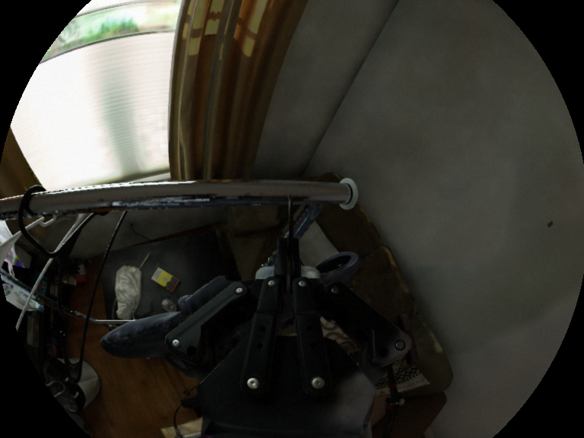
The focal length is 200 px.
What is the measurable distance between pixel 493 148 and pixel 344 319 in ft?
4.222

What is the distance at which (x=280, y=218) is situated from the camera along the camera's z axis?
157.0 cm

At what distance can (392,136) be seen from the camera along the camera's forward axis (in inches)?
48.51

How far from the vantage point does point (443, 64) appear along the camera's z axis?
0.736 m

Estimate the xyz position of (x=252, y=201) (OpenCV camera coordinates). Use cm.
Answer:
(-3.5, -1.5, 18.2)

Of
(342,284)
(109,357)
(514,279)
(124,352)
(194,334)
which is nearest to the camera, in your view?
(194,334)

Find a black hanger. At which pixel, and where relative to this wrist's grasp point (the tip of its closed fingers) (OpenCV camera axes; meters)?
[65, 248], offset (-0.296, 0.017, -0.009)

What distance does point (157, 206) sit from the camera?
0.146 m

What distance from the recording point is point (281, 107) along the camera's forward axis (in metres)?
1.226

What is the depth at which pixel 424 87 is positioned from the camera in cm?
91.0

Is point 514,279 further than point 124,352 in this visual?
Yes

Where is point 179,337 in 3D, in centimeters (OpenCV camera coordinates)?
(-5.7, 6.0, 8.1)

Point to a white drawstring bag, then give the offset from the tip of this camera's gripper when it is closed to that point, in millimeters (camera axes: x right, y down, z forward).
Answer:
(131, 289), offset (-994, 414, 785)

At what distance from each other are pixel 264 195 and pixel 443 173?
128.1cm

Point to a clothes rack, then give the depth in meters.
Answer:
(307, 198), 0.203 meters

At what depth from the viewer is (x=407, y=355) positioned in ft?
1.505

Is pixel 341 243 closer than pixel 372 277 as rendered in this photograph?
No

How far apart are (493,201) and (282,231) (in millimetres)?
1504

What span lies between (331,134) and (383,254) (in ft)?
3.670

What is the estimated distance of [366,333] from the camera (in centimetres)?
9.0
